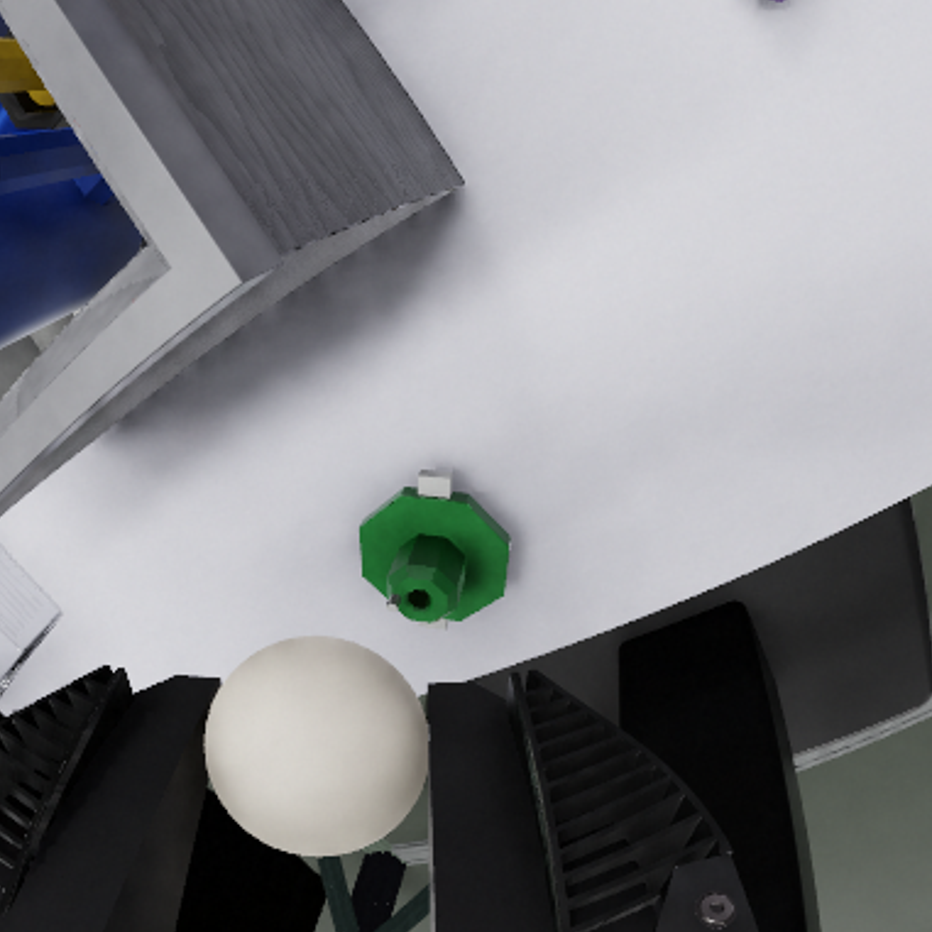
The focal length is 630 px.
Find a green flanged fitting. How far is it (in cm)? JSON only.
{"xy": [448, 571], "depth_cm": 22.5}
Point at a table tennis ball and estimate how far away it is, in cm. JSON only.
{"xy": [297, 784], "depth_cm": 8.6}
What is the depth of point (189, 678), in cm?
11.1
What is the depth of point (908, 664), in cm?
57.8
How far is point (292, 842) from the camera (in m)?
0.089
